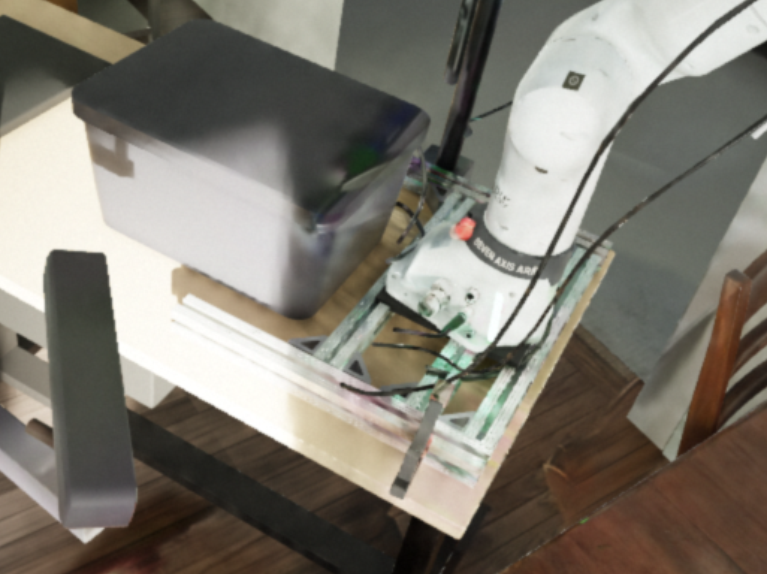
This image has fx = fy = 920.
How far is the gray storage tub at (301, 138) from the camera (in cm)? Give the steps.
Physical size ≈ 43.9 cm
Edges: (73, 88), (386, 227)
Size in the image = sqrt((386 - 73)^2 + (227 - 88)^2) = 342 px
Depth = focal length * physical size / size in the image = 920 * 43.9 / 342 = 118.1 cm
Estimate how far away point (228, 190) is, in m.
1.095
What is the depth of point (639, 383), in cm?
229.5
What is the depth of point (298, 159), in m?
1.100
